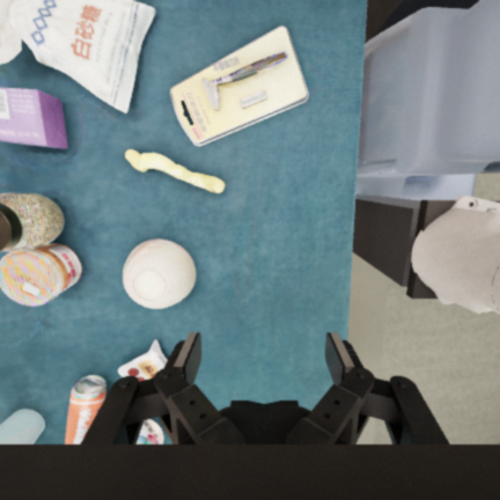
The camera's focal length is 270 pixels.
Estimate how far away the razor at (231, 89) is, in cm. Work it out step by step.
True size ≈ 18.9 cm
Edge pixels: (176, 113), (298, 61)
Size in pixels = √((298 − 176)² + (113 − 61)²) = 133 px
Depth = focal length × true size / size in pixels = 270 × 18.9 / 133 = 38.4 cm
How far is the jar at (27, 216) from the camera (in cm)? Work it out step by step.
True size ≈ 7.9 cm
Edge pixels: (16, 192), (40, 246)
Size in pixels = √((40 − 16)² + (246 − 192)²) = 59 px
Depth = focal length × true size / size in pixels = 270 × 7.9 / 59 = 36.2 cm
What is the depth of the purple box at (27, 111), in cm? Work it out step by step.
True size ≈ 6.9 cm
Edge pixels: (25, 144), (29, 89)
Size in pixels = √((29 − 25)² + (144 − 89)²) = 55 px
Depth = focal length × true size / size in pixels = 270 × 6.9 / 55 = 33.9 cm
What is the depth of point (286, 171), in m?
0.430
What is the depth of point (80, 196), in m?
0.427
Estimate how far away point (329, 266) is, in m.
0.472
